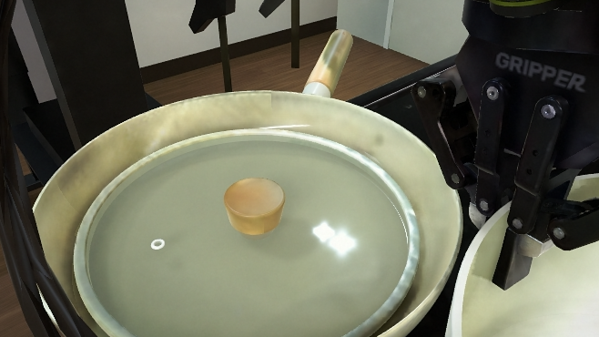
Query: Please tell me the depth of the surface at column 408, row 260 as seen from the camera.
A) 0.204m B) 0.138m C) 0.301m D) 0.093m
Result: C
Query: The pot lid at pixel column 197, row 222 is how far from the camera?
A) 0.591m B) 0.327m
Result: B
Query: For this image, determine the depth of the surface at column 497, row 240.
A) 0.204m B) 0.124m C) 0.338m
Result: A
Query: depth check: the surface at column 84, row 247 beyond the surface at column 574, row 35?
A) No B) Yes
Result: B
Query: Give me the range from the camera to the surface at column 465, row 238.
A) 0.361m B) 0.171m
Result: A
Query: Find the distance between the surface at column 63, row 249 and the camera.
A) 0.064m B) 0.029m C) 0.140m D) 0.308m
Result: D
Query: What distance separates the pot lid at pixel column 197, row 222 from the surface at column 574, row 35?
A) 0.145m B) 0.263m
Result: B
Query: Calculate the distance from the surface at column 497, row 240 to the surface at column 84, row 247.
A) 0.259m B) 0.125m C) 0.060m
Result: A
